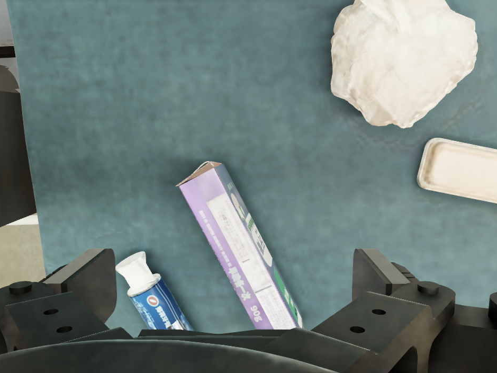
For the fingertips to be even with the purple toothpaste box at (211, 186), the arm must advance 240mm.
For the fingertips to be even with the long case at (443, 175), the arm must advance 268mm.
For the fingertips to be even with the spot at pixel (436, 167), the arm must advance 268mm.
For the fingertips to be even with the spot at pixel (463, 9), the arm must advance 291mm.
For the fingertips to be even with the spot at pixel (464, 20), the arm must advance 231mm.
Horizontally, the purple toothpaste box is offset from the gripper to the left.
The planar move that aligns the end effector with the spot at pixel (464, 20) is 177mm right and 136mm up.
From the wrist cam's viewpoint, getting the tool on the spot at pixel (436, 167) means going up.
